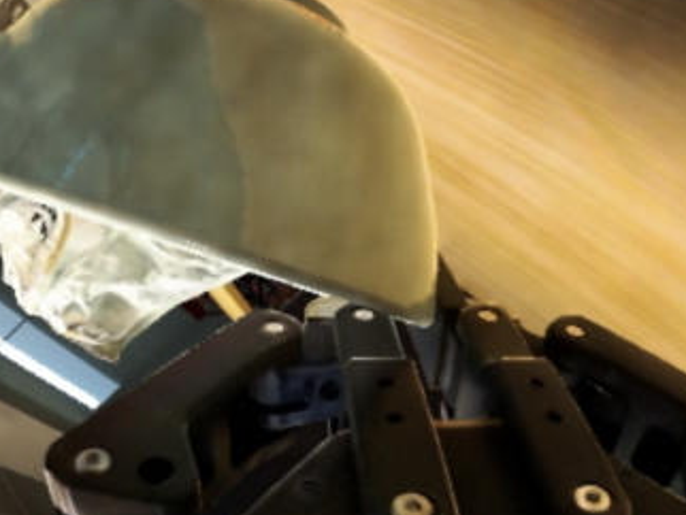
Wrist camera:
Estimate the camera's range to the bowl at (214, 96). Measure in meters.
0.096m
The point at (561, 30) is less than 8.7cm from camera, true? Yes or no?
No
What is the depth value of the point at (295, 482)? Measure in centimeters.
8.6cm
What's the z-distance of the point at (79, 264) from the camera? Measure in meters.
0.436m
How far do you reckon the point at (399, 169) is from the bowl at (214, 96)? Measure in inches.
1.5in
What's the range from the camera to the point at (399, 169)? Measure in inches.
4.7in
